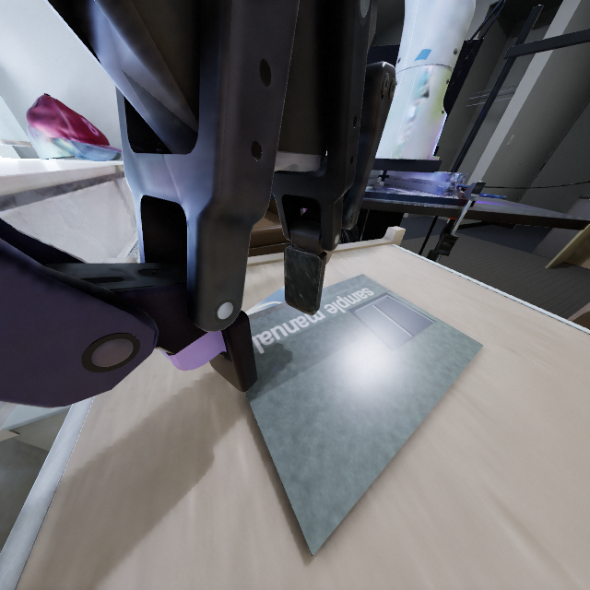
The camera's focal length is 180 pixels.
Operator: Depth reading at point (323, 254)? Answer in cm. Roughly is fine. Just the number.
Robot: 8
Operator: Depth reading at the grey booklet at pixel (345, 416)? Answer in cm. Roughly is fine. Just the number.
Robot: 9
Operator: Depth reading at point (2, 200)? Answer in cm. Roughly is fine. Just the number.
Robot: 20
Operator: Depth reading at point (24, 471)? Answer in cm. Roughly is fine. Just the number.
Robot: 17
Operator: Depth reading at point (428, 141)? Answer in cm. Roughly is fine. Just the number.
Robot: 39
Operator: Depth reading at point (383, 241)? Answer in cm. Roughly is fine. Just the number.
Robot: 29
